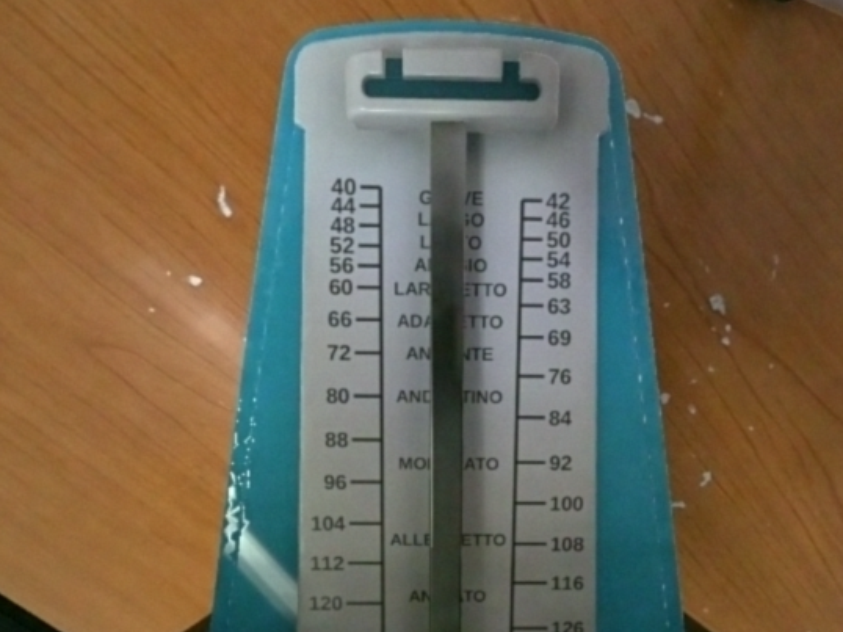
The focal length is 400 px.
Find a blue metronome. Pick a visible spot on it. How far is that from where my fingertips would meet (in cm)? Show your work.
Where the fingertips would meet: at (448, 621), depth ~ 8.9 cm
Blue metronome: at (389, 460), depth ~ 4.8 cm
Forward = object depth - fingertip depth = 4.8 - 8.9 = -4.1 cm
Right of the fingertips ~ -0.6 cm
Down from the fingertips ~ -4.5 cm
Total distance = sqrt(forward**2 + right**2 + down**2) = sqrt((-4.1)**2 + (-0.6)**2 + (-4.5)**2) = 6.1 cm
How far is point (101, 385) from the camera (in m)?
0.165
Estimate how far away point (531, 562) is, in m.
0.050
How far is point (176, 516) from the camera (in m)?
0.180
